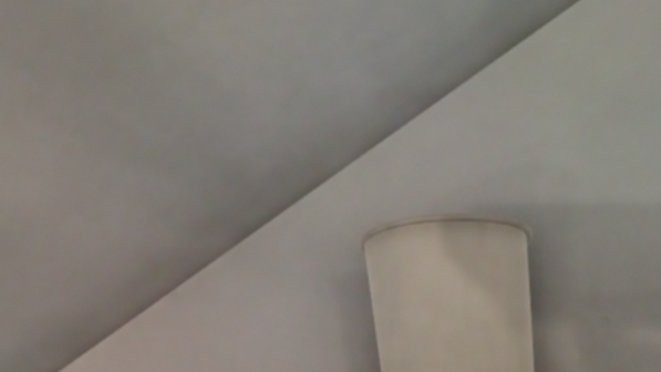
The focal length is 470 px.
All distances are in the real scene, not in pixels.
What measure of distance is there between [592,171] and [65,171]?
0.832 ft

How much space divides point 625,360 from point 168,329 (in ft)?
0.772

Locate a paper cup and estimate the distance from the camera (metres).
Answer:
[477, 261], 0.168 metres

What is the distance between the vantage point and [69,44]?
187 mm

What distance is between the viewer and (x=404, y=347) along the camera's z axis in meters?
0.170

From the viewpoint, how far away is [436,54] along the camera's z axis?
11.16 inches

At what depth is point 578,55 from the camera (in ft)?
0.860

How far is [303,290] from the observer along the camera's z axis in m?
0.262

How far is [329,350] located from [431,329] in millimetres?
90

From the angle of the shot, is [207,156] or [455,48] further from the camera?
[455,48]

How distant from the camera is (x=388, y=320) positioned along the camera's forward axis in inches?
7.03

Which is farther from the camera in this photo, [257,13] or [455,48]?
[455,48]

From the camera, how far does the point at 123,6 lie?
186 mm

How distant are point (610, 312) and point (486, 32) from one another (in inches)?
6.75

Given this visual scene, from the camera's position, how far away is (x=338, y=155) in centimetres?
30.7

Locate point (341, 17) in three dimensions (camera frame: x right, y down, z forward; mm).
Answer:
(5, -84, 236)

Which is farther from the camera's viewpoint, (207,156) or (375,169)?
(375,169)

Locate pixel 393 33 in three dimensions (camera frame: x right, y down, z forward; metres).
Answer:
(0.034, -0.083, 0.258)
